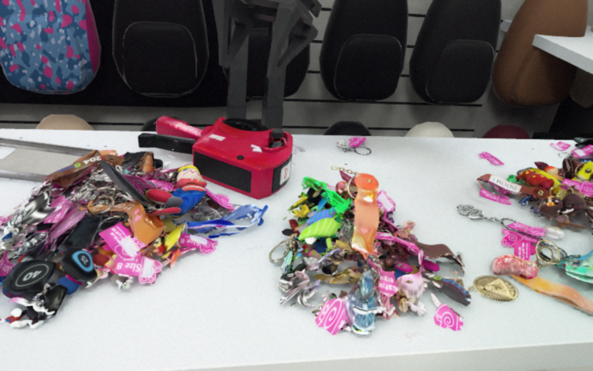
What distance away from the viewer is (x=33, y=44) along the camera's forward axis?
146.1 cm

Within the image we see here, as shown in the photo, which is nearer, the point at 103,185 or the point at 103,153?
the point at 103,185

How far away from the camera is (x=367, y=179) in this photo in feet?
1.75

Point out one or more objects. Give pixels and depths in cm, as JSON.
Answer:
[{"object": "red price labeller", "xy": [225, 146], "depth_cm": 66.0}, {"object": "keychain", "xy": [522, 274], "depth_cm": 54.8}]

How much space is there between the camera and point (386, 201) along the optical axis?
2.073 ft

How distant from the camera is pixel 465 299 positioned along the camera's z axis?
50.3cm

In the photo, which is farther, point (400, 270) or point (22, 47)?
point (22, 47)

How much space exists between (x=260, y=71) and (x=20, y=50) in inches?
29.07

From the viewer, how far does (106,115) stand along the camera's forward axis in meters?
1.89

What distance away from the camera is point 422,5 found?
1871 mm

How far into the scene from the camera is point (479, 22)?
1695 mm

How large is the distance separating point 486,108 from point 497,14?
0.52 metres

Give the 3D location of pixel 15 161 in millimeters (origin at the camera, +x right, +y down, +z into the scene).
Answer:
(-388, -32, 662)

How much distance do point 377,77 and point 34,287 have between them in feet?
4.76

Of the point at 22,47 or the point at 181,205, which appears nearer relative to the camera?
the point at 181,205

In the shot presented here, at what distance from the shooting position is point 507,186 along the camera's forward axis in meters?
0.71

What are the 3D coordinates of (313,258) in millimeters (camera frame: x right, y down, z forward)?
(18, 78, 515)

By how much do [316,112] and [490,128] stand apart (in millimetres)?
766
